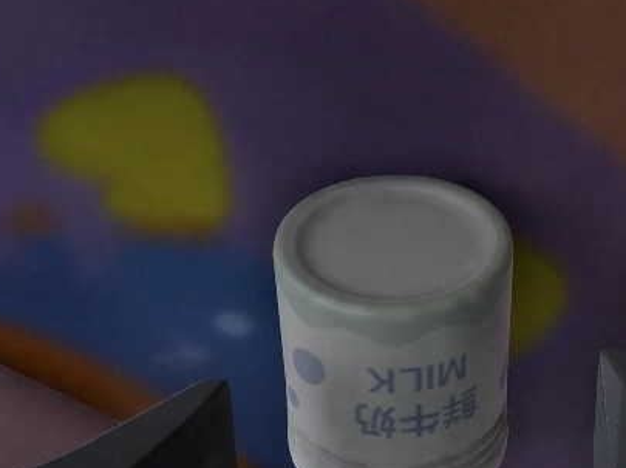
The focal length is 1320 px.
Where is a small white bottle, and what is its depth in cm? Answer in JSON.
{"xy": [413, 428], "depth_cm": 14.3}
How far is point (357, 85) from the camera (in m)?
0.146
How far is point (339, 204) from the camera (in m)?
0.150
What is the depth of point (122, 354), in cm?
17.0
